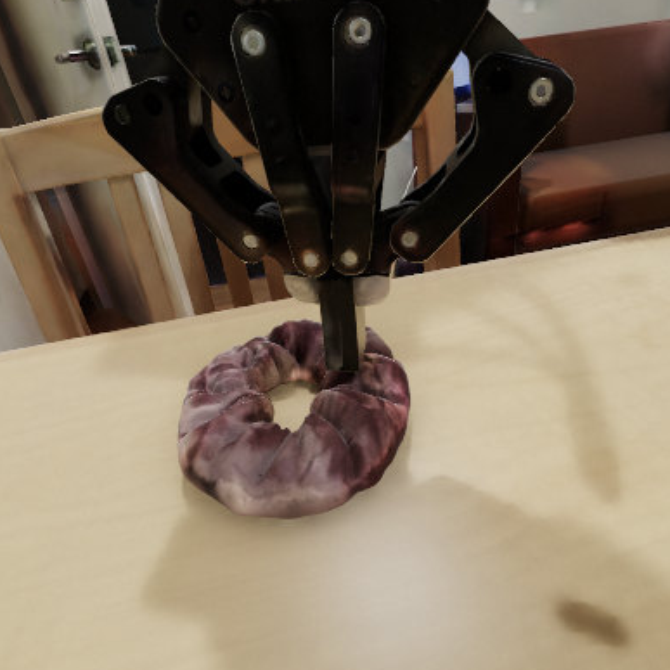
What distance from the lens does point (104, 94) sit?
1.238m

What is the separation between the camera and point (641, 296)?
25.4 centimetres

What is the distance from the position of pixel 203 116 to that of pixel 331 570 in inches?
5.65

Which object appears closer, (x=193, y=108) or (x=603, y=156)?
(x=193, y=108)

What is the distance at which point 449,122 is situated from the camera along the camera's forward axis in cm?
50.5

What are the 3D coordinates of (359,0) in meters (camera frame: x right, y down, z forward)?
(0.006, -0.075, 0.110)

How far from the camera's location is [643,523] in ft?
0.464

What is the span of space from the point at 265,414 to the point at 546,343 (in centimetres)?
13.8

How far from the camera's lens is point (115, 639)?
131 millimetres

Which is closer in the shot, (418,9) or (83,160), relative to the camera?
(418,9)

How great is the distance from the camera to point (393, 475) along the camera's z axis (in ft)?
0.555

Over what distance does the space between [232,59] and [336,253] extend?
0.186ft

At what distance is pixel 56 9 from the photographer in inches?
48.62

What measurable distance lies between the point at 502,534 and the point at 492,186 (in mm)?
102

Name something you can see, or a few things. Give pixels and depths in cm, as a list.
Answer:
- mauve scrunchie [267,461]: 16.6 cm
- chair [23,236]: 46.9 cm

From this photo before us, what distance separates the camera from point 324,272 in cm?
15.1

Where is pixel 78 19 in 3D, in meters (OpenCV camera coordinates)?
(-0.604, -0.741, 1.164)

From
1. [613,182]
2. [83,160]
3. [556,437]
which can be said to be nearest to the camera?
[556,437]
